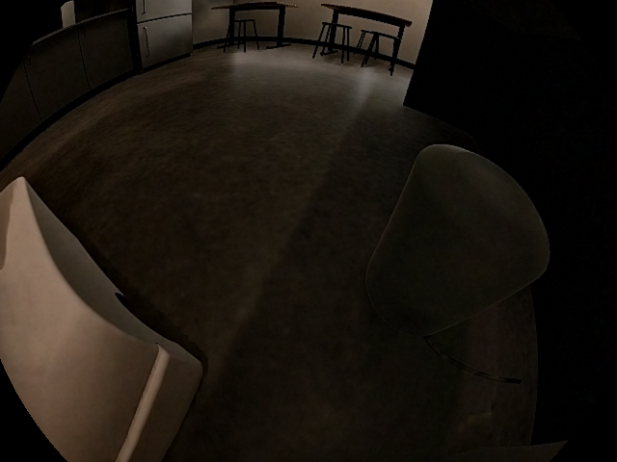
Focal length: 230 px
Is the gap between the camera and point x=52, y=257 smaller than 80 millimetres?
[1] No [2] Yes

1

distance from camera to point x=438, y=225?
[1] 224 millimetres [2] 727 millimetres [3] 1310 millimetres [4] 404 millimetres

1

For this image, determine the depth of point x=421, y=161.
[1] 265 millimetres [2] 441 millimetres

1

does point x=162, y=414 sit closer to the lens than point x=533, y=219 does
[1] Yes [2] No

1

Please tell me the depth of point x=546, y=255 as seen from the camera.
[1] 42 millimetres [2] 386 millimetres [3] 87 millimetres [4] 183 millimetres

4

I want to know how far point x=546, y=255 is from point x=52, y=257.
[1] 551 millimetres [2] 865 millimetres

1

